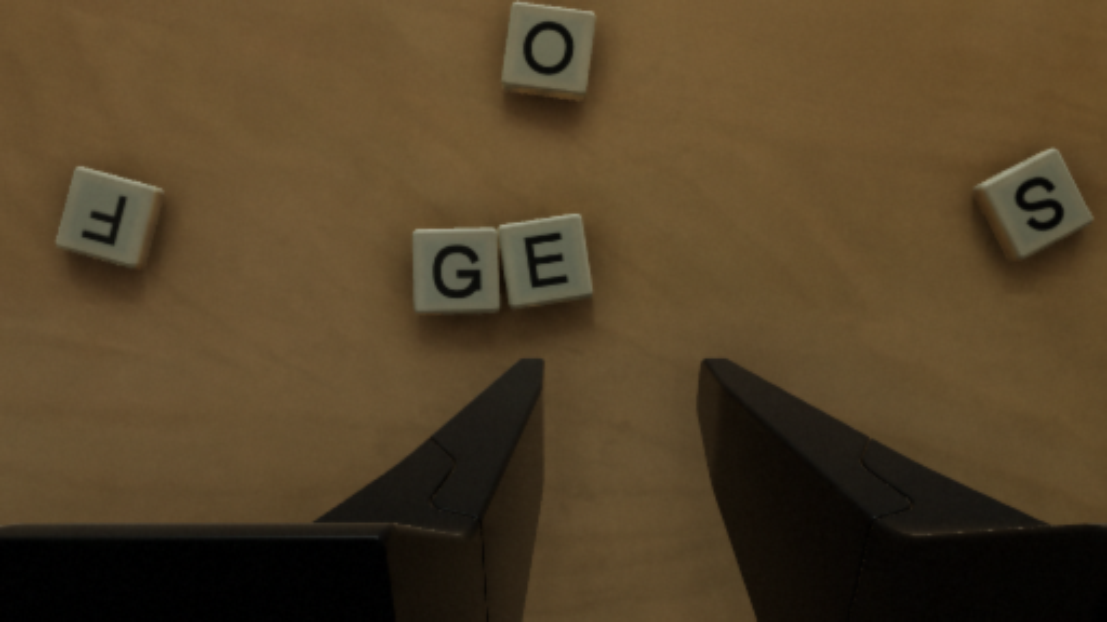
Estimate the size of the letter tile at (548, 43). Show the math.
Real span ≈ 1.9 cm
Edges: (542, 94), (554, 6)
Span in pixels = √((554 - 542)² + (94 - 6)²) = 89 px
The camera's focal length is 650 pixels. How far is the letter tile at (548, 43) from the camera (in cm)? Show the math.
Depth = focal length × real span / span in pixels = 650 × 1.9 / 89 = 13.9 cm
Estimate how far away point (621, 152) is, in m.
0.14
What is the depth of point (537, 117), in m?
0.14
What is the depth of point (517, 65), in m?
0.14
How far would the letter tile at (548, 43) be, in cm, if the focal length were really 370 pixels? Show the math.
Depth = focal length × real span / span in pixels = 370 × 1.9 / 89 = 7.9 cm
